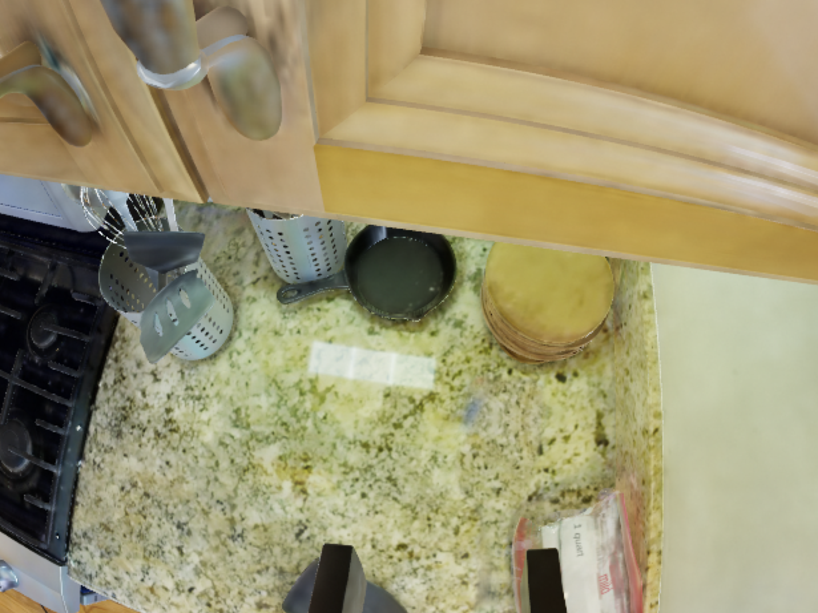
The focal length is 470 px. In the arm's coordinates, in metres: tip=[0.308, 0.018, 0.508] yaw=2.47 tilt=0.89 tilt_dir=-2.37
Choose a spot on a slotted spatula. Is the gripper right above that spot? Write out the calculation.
Slotted spatula: pixel (196, 298)
Where the gripper would land: (404, 502)
Gap right in the image ≈ -0.199 m
Gap up in the image ≈ 0.161 m
Image right, in the arm's axes = (cos(yaw), sin(yaw)) = (cos(2.47), sin(2.47)) = (-0.783, 0.622)
Image up, in the arm's axes = (-sin(yaw), cos(yaw)) = (-0.622, -0.783)
Move = gap right · image right + gap up · image up = -0.199 · (-0.783, 0.622) + 0.161 · (-0.622, -0.783) = (0.056, -0.250) m
New position = tip + move = (0.308, 0.018) + (0.056, -0.250) = (0.364, -0.232) m
Distance to move = √(0.056² + (-0.250)²) = 0.256 m
Lined up (within 0.02 m)? 0.256 ≥ 0.02, so no
